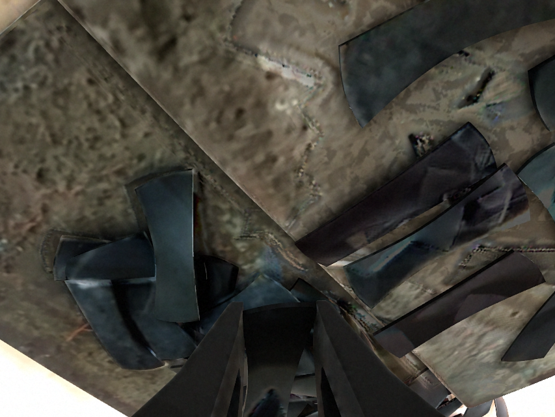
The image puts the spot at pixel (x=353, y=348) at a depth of 6.8cm.
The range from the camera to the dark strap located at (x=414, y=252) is 12.4cm.
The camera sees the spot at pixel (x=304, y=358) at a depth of 14.5cm.
